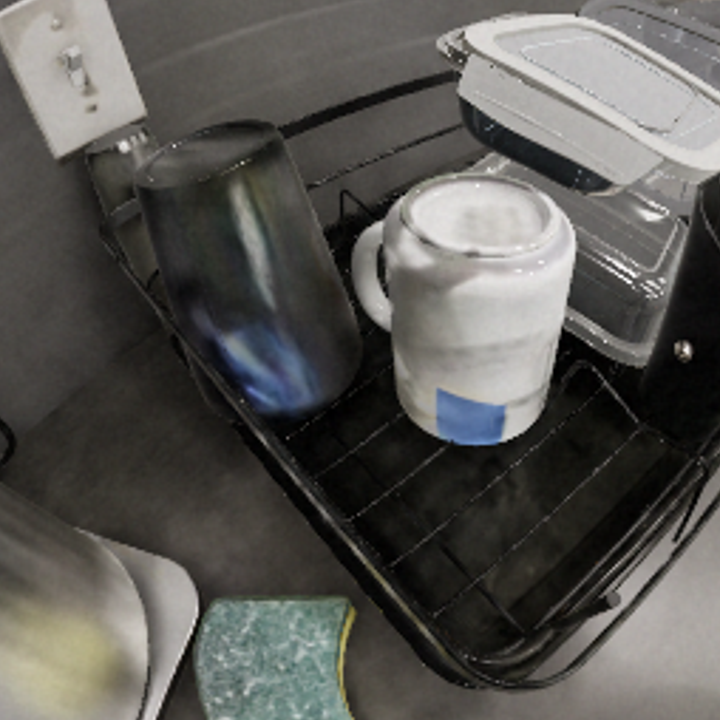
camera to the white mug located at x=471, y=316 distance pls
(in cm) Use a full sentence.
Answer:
The range from the camera to the white mug located at x=471, y=316 is 17.3 centimetres.
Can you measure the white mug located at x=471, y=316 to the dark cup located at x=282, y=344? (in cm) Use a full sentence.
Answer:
The actual distance between the white mug located at x=471, y=316 and the dark cup located at x=282, y=344 is close to 8.4 centimetres.
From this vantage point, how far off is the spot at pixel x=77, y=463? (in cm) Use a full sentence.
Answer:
The scene depth at the spot at pixel x=77, y=463 is 31.0 centimetres.
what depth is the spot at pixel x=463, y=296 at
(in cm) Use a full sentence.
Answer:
The camera is separated from the spot at pixel x=463, y=296 by 16.7 centimetres.
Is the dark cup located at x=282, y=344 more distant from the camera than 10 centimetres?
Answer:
yes
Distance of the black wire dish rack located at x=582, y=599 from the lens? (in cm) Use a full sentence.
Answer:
The distance from the camera to the black wire dish rack located at x=582, y=599 is 14.0 centimetres.
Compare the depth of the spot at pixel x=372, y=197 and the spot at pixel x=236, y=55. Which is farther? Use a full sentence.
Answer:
Between the spot at pixel x=372, y=197 and the spot at pixel x=236, y=55, the more distant from the lens is the spot at pixel x=372, y=197.
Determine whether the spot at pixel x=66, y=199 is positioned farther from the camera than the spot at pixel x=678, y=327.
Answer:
yes
